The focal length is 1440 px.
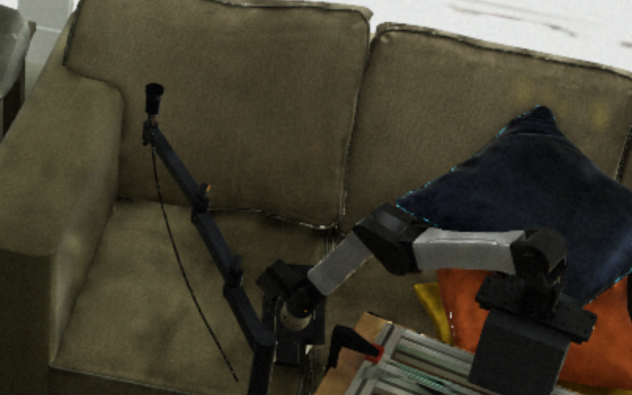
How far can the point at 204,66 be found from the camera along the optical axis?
3087 mm

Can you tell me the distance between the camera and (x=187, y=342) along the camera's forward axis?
2.880 m

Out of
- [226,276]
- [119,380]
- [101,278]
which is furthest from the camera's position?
[101,278]

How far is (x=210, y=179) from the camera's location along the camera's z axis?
314.8cm

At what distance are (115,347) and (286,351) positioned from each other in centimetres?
34.0

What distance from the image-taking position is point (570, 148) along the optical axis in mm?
3023

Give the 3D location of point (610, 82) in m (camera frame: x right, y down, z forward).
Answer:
(0.641, -0.251, 3.116)

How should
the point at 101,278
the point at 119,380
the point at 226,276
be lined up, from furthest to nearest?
the point at 101,278
the point at 119,380
the point at 226,276

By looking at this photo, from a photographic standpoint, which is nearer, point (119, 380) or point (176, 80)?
point (119, 380)

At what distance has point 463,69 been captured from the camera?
309.6 cm

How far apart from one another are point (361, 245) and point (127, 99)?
2.637 ft

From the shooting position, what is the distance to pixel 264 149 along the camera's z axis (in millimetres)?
3117

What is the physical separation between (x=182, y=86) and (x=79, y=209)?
1.419ft

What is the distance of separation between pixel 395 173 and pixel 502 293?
0.767 meters

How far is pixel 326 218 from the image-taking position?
3.185m

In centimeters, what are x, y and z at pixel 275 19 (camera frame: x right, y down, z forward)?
(-8.8, -38.4, 310.6)

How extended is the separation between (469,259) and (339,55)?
2.772 ft

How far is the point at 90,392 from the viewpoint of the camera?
2.819 m

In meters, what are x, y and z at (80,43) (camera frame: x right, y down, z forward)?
(-0.502, -0.330, 3.077)

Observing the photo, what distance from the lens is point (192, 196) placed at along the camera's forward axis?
2.449 meters

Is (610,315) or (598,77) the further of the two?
(598,77)

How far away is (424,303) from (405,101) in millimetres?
441

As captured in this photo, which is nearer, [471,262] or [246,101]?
[471,262]
